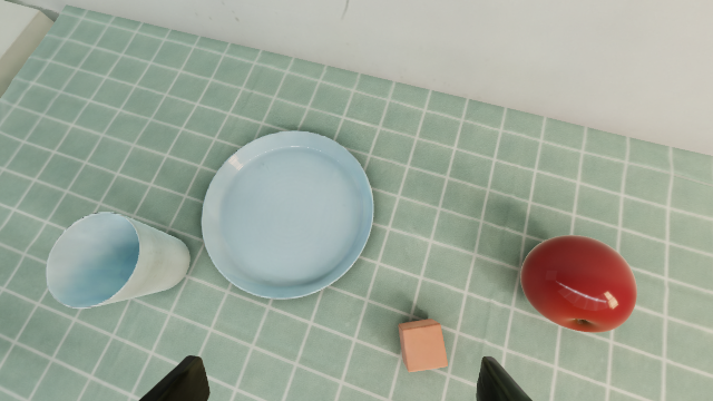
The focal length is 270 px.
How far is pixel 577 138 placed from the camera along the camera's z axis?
12.59 inches

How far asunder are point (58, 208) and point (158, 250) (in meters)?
0.192

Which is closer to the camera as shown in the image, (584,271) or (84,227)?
(584,271)

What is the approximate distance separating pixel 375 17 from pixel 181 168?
0.277m

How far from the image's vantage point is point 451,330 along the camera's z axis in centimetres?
26.8

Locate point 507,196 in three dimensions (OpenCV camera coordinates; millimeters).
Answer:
(169, -4, 304)

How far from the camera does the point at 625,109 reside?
285 millimetres

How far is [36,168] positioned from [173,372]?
42.0cm

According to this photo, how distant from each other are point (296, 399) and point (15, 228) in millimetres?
372

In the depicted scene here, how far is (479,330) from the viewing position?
0.267 meters

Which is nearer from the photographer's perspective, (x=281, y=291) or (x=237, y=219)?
(x=281, y=291)

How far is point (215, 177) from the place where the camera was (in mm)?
298

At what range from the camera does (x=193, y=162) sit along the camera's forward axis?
327 mm

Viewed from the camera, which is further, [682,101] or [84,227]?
[682,101]

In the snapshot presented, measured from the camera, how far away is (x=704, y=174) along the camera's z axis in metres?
0.304

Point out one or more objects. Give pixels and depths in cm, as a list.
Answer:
- orange cube [427, 344]: 23.5 cm
- blue cup [96, 248]: 25.0 cm
- blue plate [287, 247]: 29.0 cm
- red apple [607, 290]: 20.4 cm

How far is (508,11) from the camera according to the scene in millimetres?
231

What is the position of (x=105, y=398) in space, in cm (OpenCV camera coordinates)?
(-24.1, 19.0, 26.1)
